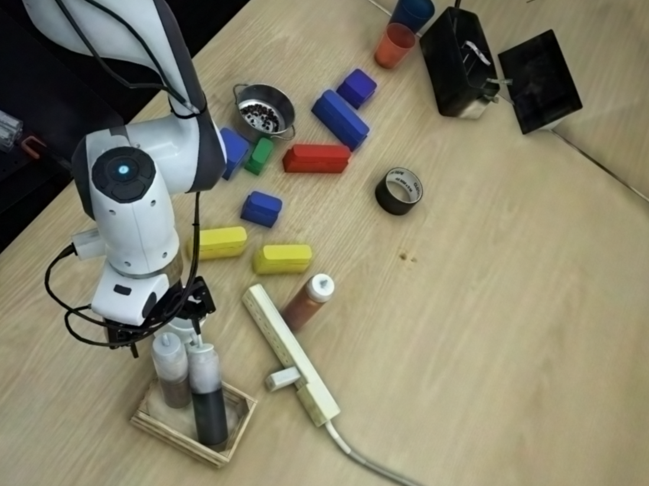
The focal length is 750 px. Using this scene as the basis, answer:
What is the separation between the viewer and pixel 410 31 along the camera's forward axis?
1.702 meters

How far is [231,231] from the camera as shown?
1.313 meters

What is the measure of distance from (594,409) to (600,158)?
68.4 centimetres

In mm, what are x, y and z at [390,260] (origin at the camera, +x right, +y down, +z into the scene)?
(132, 36, 1488)

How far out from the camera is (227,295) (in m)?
1.320

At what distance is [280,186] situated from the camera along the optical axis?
4.831ft

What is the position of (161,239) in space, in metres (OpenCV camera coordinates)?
(-0.187, -0.004, 0.855)

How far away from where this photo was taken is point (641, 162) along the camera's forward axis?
1.934m

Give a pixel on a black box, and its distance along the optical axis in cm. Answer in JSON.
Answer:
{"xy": [460, 56], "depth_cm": 168.2}

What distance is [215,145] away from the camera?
0.901 meters

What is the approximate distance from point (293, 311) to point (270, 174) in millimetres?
325

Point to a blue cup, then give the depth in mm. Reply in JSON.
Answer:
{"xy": [407, 5], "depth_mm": 1746}

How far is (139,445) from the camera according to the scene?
1.146 meters

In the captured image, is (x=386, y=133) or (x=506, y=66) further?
(x=506, y=66)

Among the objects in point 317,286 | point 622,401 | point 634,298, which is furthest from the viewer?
point 634,298

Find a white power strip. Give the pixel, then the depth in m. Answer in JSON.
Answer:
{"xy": [284, 338], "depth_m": 1.266}

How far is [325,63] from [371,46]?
0.487ft

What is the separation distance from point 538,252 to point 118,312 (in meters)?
1.056

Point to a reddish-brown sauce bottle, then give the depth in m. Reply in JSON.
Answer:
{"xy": [305, 307], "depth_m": 1.249}

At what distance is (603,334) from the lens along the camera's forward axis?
1.610 m

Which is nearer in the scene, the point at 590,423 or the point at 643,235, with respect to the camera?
the point at 590,423

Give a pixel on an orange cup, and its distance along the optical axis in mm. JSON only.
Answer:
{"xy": [384, 56], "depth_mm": 1701}
